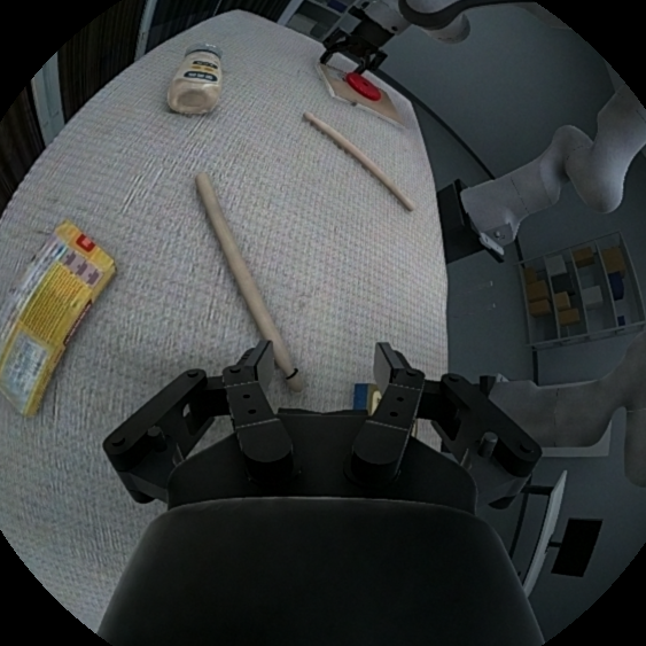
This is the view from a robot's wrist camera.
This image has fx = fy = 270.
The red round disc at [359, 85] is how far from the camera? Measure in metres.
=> 0.400
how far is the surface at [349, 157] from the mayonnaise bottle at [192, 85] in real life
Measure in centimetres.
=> 25.4
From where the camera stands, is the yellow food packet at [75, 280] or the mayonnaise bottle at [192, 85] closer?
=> yellow food packet
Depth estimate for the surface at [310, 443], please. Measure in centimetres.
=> 7.0
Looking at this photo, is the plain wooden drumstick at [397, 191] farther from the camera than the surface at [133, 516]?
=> Yes.
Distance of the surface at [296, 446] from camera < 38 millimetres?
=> No.
